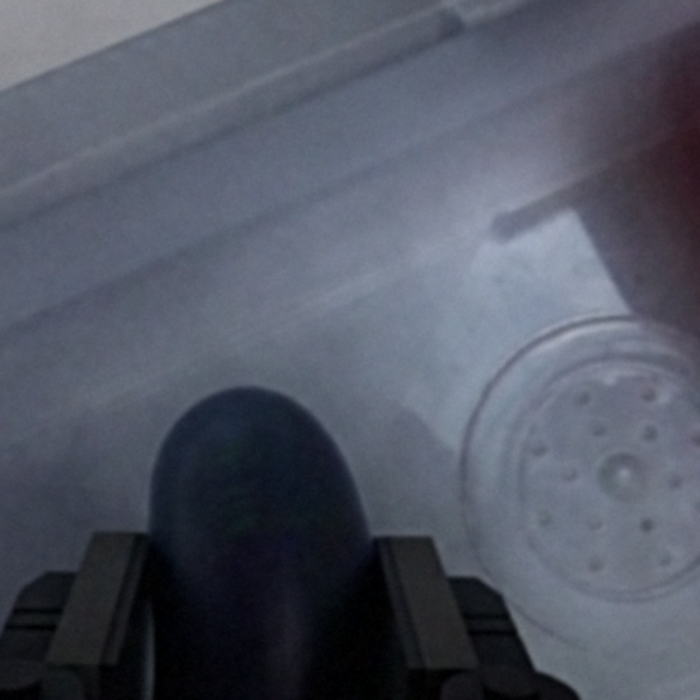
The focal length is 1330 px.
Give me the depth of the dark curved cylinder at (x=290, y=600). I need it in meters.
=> The dark curved cylinder at (x=290, y=600) sits about 0.14 meters away.
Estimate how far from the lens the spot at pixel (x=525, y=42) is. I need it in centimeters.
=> The spot at pixel (x=525, y=42) sits about 21 centimeters away.
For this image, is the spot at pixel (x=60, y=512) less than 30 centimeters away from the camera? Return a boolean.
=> True
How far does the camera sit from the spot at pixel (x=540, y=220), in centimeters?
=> I'd estimate 25 centimeters.
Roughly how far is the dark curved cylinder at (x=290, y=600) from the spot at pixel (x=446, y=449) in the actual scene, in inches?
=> They're about 4 inches apart.
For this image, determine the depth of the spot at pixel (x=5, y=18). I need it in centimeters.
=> Estimated at 18 centimeters.
